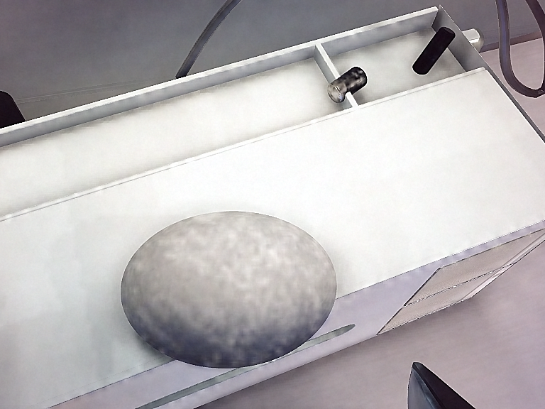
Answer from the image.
From where the camera is, is the spot at (28, 267) the more distant one compared to the spot at (330, 292)? Yes
What depth does the camera see the spot at (512, 246) at? In cm, please. 21.7
What is the distance between the camera and the spot at (172, 336)? In cm, please. 14.2
depth of the spot at (243, 285)
In cm, please. 13.7
What is the depth value of the spot at (52, 139)? In cm, please. 21.2
Would the spot at (404, 394) be more than 50 centimetres from the camera in this shot? No
Please give distance of the spot at (52, 139) from the spot at (172, 336). In cm, please. 11.6
